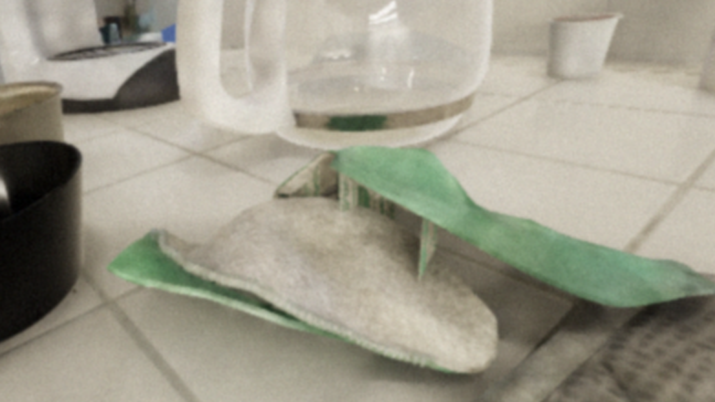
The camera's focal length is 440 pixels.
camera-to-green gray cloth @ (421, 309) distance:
13.7 centimetres
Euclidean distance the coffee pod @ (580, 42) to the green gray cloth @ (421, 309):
34.6 centimetres
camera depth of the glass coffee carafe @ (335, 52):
23.6 centimetres
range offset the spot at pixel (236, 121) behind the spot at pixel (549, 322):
7.8 centimetres
